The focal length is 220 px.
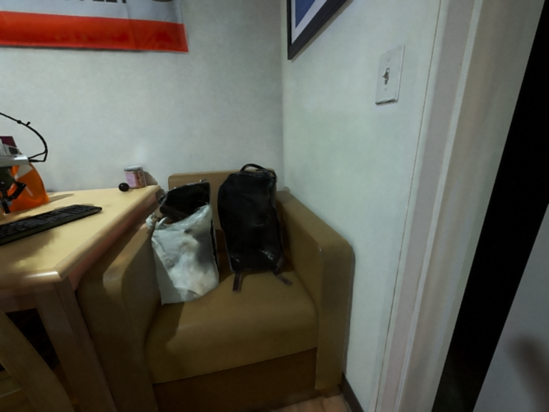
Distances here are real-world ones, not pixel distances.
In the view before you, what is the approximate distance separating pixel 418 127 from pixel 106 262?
2.795ft

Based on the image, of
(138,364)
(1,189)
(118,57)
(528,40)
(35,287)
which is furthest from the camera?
(118,57)

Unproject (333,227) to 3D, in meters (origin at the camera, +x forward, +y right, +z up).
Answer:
(0.864, 0.227, -0.081)

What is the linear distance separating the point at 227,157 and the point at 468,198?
1160 mm

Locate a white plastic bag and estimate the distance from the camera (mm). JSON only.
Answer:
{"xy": [181, 282], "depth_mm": 799}

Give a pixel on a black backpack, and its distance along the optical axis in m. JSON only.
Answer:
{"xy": [261, 236], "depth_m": 0.974}

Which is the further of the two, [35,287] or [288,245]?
[288,245]

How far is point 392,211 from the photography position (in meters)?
0.548

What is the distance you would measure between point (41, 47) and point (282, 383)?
1.783 metres

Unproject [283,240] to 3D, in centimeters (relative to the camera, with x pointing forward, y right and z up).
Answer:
(118.3, 4.7, -18.3)

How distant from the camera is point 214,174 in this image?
3.865 feet

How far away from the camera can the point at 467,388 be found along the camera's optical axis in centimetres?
93.4

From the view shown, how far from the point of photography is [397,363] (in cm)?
62.9

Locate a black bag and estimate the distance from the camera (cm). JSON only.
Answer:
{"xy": [178, 204], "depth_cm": 83.9}

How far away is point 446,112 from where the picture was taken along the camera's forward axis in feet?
1.402

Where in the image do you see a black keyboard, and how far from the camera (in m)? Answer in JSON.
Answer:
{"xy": [49, 219], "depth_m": 0.723}

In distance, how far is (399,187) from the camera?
1.706 ft

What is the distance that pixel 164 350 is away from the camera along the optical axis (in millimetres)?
679

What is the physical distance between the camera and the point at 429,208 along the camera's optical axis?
488 millimetres

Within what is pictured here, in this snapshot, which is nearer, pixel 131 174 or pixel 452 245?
pixel 452 245

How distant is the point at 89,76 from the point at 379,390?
1.753m
